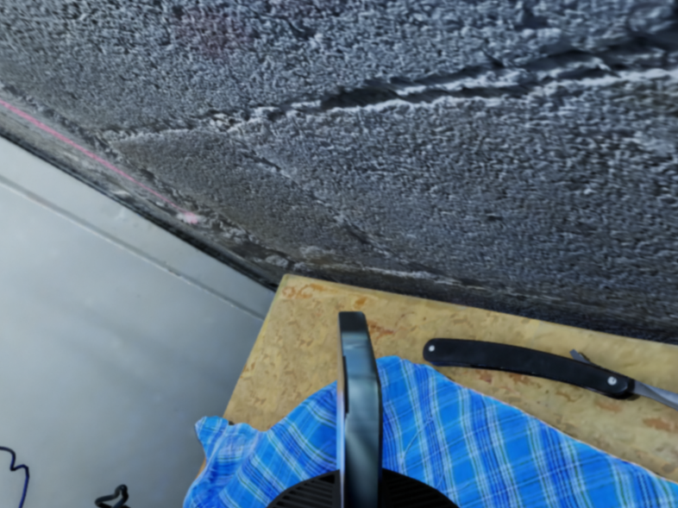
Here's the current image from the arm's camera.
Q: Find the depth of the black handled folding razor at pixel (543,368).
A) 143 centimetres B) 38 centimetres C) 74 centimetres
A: B
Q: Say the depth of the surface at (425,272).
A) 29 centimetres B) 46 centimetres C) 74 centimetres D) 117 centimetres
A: B
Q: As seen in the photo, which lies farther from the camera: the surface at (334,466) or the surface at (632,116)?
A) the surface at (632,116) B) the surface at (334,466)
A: B
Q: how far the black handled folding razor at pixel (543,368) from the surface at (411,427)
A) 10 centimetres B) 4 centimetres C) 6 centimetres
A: A
